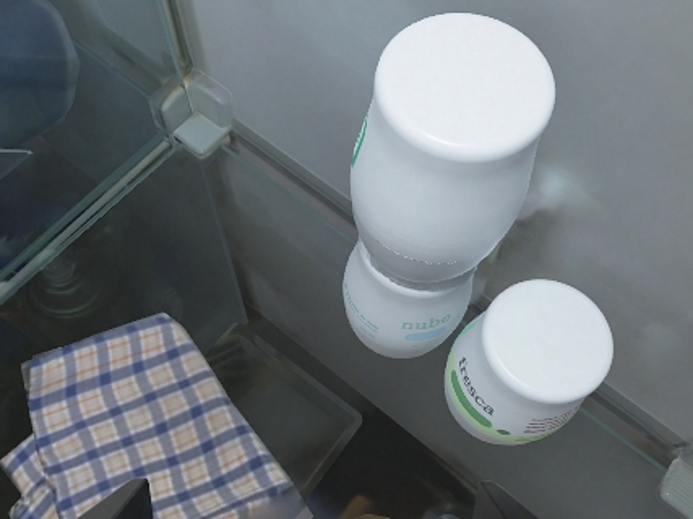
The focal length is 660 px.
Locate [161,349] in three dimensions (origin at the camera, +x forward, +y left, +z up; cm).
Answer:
(29.4, 8.4, -4.1)

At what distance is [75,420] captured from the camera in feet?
0.919

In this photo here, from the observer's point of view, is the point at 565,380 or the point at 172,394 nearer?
the point at 565,380

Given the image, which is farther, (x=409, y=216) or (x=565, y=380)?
(x=565, y=380)

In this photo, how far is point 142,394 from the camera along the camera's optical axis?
28.7 centimetres

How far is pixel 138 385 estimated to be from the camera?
0.945ft

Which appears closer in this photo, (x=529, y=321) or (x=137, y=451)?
(x=529, y=321)

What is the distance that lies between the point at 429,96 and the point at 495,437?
0.150 m

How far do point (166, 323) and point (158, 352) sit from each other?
0.014 metres

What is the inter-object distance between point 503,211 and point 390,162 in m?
0.037

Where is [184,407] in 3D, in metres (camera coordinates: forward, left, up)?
(0.285, 0.072, -0.065)

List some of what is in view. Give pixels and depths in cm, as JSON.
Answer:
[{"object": "white roll-on bottle", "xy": [495, 365], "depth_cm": 22.4}]

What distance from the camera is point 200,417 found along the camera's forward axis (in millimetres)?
283

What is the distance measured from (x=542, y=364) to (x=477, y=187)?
0.082 m

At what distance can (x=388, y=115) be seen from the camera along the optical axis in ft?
0.540

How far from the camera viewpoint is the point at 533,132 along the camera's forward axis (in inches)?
6.40

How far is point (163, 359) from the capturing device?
11.51 inches

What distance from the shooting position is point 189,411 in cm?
28.4
